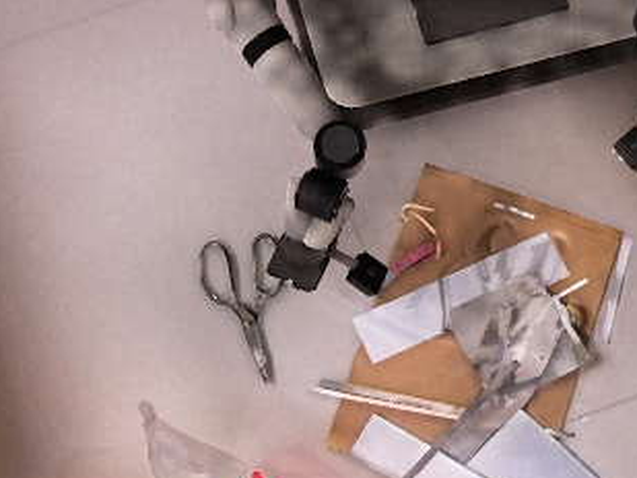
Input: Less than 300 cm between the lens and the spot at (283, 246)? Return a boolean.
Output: true
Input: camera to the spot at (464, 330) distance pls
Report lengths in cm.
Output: Its depth is about 212 cm.
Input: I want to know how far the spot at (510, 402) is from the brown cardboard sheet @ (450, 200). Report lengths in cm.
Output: 30 cm
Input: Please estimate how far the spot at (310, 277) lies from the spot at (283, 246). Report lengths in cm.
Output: Best guess: 5 cm.
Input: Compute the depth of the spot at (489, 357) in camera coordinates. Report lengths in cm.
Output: Close to 211 cm.
